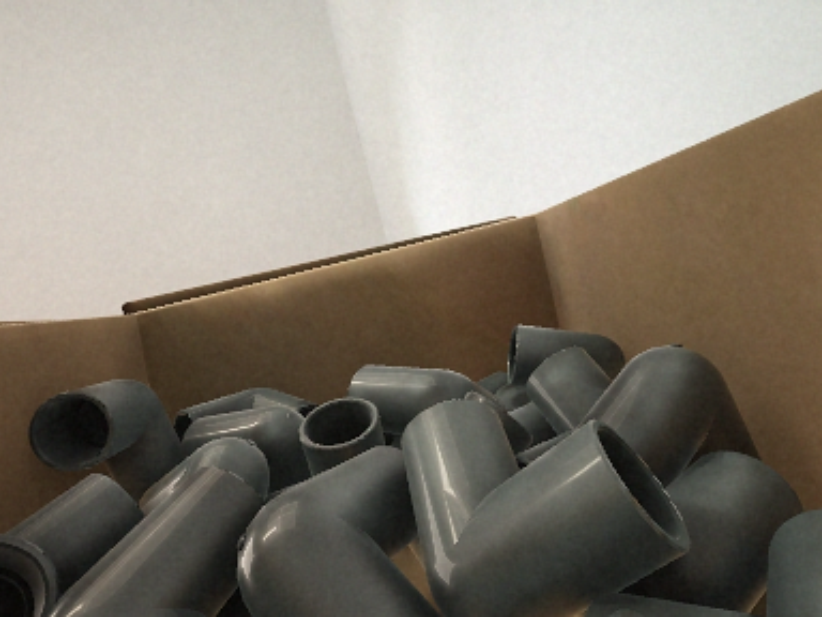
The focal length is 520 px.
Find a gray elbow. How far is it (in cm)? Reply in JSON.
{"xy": [600, 547], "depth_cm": 8.1}
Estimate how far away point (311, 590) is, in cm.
9.1
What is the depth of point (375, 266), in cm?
26.3
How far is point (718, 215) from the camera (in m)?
0.14
